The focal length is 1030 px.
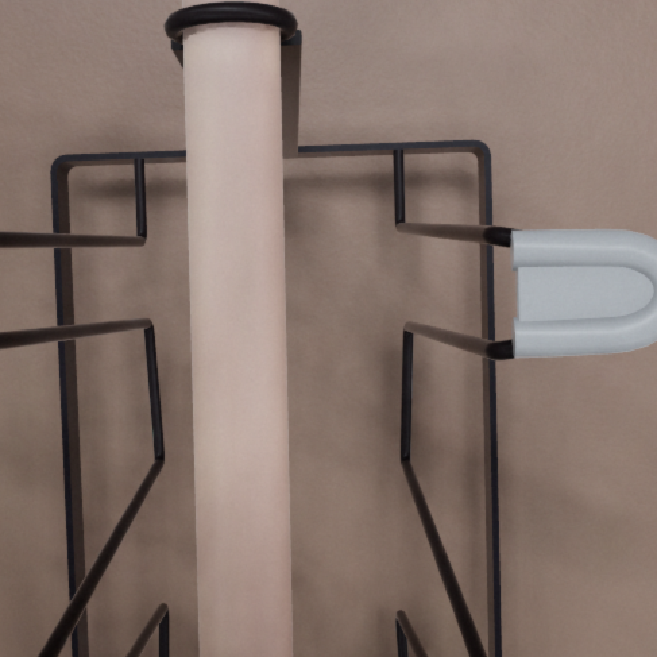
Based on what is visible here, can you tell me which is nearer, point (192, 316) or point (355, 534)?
point (192, 316)

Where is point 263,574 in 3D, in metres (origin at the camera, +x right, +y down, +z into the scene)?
(-0.009, 0.034, 0.141)

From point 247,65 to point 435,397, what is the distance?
213 millimetres

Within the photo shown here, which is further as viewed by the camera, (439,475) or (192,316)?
(439,475)

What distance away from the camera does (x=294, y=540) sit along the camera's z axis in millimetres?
340

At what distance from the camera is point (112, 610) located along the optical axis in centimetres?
34.0

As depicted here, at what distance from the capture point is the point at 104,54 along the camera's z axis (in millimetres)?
332

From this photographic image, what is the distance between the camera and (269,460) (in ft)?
0.463

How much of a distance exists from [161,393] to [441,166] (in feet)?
0.385

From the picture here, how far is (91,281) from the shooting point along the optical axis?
0.336m

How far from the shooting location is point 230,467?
140mm

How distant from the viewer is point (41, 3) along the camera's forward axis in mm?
332

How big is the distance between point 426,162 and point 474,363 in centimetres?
6.7

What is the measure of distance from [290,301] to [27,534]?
0.117 metres

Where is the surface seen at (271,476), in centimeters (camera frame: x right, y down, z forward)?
(-0.8, 2.0, 14.2)

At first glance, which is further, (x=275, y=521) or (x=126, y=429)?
(x=126, y=429)

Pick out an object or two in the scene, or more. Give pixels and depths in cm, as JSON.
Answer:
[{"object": "cup holder", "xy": [232, 225], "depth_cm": 13.8}]

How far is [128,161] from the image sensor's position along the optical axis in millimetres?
310
